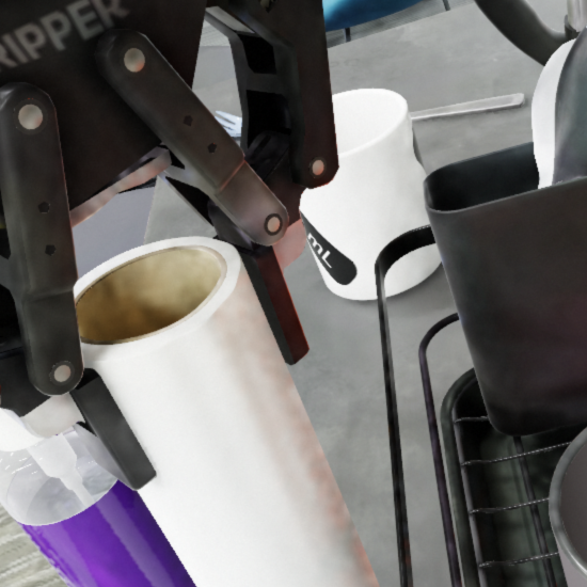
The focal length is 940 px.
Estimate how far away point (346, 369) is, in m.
0.555
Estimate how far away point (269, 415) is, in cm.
24.5
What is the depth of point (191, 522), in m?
0.251
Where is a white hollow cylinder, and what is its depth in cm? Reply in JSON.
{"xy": [161, 339], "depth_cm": 21.8}
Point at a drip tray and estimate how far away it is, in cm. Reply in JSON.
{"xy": [446, 423], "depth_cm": 42.4}
